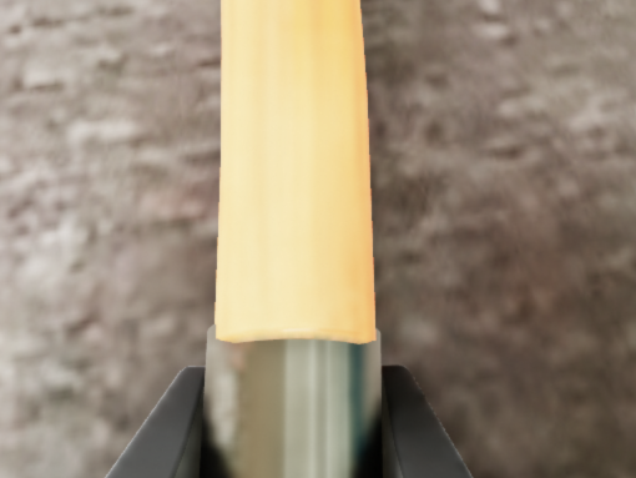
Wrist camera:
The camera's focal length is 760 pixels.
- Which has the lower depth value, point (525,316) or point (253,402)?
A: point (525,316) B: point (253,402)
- B
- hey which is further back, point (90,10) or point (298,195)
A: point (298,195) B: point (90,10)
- B
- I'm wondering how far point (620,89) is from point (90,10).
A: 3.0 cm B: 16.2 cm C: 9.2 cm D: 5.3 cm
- C
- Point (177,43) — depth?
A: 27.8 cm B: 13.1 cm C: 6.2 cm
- B
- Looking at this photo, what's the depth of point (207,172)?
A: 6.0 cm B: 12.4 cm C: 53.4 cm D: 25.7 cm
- B
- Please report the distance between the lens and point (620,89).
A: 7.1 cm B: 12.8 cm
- B
